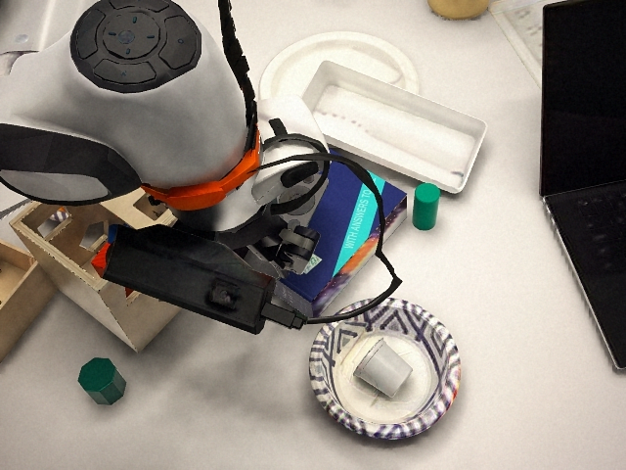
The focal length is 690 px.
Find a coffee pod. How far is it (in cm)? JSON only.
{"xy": [390, 368], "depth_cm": 69.7}
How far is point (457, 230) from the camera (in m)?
0.833
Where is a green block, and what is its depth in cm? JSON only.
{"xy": [92, 376], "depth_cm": 71.8}
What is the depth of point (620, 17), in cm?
75.2
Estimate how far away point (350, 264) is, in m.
0.781
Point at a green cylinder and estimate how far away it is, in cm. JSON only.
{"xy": [426, 218], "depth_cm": 81.4}
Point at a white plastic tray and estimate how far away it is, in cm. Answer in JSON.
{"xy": [414, 151], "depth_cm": 88.8}
